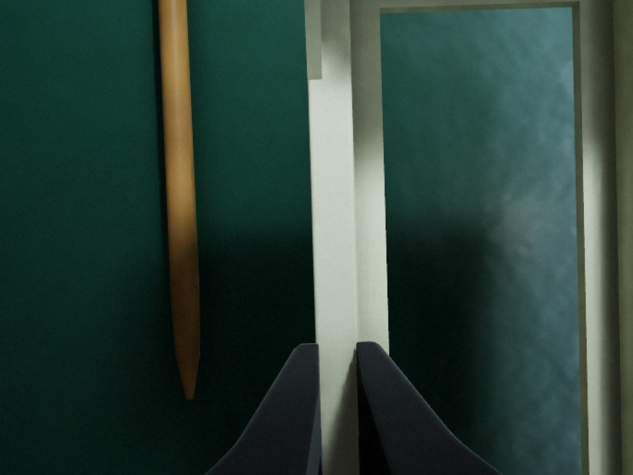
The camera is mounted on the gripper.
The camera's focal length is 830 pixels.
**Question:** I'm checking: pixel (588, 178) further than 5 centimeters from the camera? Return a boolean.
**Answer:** True

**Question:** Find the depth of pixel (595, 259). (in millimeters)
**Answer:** About 125 millimeters

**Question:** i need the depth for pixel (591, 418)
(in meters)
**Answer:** About 0.126 meters

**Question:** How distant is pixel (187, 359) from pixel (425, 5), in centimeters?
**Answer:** About 9.8 centimeters

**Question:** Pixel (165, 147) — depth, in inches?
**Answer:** About 7.2 inches

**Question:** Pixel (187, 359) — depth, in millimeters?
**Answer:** About 184 millimeters

